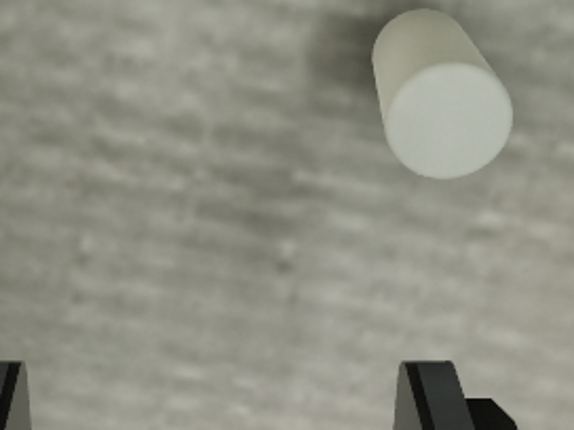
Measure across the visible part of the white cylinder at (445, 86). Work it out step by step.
Physical span: about 1.8 cm
Endpoints: (384, 132), (483, 59)
Apparent span = sqrt((483 - 384)^2 + (132 - 59)^2) = 123 px
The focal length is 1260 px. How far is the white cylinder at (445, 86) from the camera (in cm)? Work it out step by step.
Distance = focal length * physical span / apparent span = 1260 * 1.8 / 123 = 18.4 cm
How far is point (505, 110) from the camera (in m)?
0.19
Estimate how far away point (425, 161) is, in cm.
19.2
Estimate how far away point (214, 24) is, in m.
0.21
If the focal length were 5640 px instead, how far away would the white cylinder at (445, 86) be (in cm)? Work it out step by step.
Distance = focal length * physical span / apparent span = 5640 * 1.8 / 123 = 82.5 cm
